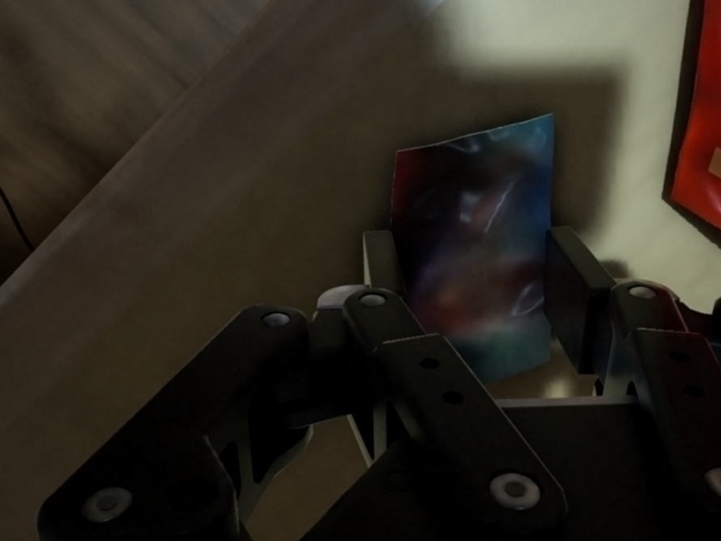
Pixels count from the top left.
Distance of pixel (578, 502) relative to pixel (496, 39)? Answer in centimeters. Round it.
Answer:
11 centimeters
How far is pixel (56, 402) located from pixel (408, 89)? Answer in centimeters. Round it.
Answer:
13 centimeters
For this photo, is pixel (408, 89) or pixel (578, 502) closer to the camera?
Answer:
Pixel (578, 502)
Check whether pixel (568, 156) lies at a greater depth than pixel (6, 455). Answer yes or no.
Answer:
No
